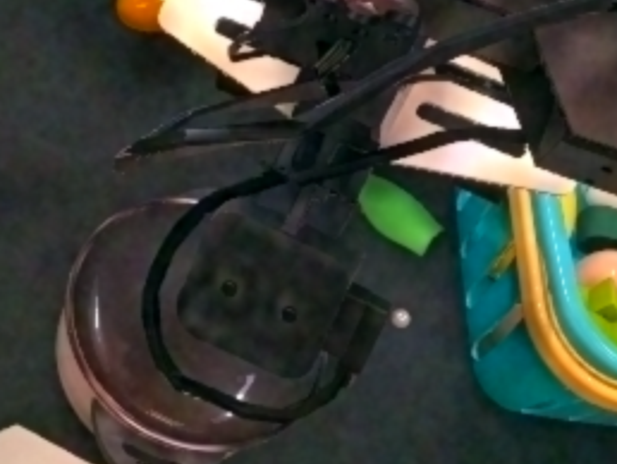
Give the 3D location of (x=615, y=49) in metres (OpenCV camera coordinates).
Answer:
(0.067, -0.040, 0.274)

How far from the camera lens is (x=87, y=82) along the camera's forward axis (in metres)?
0.652

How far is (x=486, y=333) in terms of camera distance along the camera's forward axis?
0.647m

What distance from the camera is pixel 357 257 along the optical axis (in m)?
0.380

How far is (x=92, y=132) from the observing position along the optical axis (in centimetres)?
63.9

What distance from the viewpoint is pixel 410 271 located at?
68.0cm

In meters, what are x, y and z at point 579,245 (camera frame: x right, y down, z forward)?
(0.160, 0.008, 0.732)

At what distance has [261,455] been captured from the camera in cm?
59.4

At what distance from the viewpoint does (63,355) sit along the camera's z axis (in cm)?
54.9

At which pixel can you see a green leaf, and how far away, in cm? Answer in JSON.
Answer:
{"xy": [407, 223], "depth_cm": 68.2}

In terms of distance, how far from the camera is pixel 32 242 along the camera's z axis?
0.597 metres

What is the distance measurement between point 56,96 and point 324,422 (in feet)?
0.715
